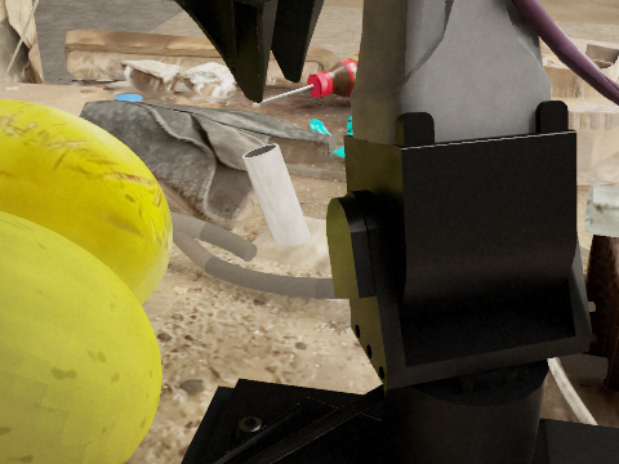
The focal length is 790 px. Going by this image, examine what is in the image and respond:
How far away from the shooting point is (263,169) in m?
0.618

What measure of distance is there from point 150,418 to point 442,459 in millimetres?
163

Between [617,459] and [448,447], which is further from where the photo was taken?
[617,459]

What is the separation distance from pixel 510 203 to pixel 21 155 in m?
0.316

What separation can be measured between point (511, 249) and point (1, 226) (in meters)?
0.239

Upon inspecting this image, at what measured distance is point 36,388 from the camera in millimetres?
341

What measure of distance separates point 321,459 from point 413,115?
0.515 ft

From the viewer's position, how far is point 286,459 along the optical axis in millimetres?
333

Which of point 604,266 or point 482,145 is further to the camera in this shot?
point 604,266

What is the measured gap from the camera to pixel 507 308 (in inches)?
12.04

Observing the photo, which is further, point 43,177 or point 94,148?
point 94,148

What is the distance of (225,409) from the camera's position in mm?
362

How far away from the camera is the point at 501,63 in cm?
26.4

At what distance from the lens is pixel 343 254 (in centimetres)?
28.4

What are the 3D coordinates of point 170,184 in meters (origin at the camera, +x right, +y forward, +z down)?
(-0.123, 0.709, -0.042)

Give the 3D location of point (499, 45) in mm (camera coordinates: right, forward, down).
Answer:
(64, 263, -62)

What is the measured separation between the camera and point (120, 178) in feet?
1.644
